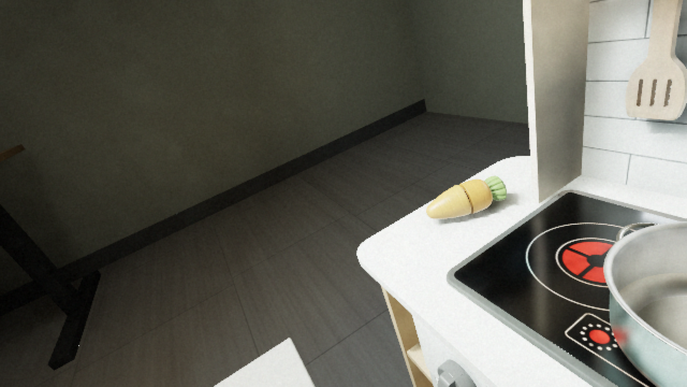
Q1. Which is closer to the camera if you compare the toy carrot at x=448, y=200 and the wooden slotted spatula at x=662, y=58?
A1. The wooden slotted spatula

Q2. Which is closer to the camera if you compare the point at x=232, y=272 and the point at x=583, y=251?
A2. The point at x=583, y=251

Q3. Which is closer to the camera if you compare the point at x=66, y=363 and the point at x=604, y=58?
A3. The point at x=604, y=58

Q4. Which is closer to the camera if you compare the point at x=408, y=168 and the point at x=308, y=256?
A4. The point at x=308, y=256

